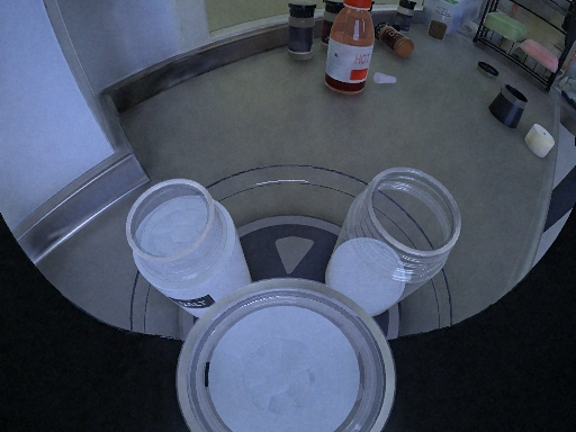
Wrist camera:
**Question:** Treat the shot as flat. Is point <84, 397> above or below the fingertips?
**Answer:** below

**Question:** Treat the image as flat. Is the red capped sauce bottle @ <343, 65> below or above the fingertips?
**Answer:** above

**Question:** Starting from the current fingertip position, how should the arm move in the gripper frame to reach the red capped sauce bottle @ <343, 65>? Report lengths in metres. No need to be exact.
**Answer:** 0.07 m right, 0.18 m up and 0.24 m forward

